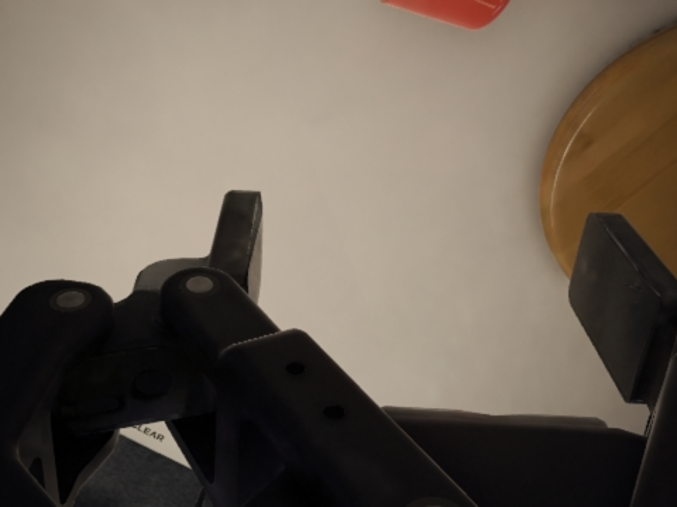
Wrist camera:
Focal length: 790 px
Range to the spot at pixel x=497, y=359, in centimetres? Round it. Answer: Approx. 45 cm.
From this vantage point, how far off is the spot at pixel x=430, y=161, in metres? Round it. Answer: Approx. 0.39 m.
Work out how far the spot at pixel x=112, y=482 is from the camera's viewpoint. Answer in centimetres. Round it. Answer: Approx. 171 cm.
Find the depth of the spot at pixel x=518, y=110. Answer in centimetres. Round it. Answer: Approx. 37 cm.
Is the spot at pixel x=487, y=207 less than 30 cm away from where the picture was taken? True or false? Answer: False.
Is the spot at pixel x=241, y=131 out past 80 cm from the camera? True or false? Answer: False.
